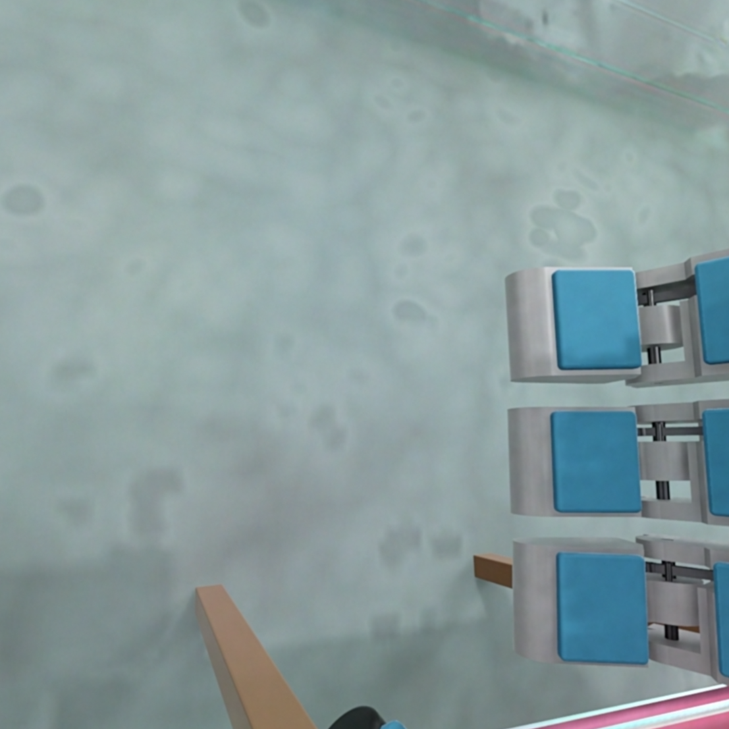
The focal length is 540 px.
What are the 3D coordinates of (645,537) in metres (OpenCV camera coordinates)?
(0.069, 0.042, 0.129)

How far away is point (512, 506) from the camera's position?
4.81 inches

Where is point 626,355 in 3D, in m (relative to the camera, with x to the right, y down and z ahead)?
(0.057, -0.002, 0.115)

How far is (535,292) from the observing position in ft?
0.390

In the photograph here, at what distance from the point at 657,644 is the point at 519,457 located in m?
0.052

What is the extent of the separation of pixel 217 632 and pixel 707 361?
1.941 feet

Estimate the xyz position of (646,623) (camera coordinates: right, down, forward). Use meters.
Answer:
(0.059, 0.054, 0.110)

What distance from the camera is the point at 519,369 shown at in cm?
11.9

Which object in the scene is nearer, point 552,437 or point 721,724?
point 552,437

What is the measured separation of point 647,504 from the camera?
12.3 cm

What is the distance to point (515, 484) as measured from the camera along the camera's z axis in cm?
12.1

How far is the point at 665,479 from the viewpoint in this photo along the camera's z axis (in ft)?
0.397

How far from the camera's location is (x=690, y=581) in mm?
121

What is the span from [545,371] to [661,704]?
6.43 inches

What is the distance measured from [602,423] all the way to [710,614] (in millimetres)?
45

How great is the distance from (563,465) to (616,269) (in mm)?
45

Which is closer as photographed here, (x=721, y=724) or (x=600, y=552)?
(x=600, y=552)

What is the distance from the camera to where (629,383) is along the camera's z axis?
128 millimetres

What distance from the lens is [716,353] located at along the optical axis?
0.363 ft
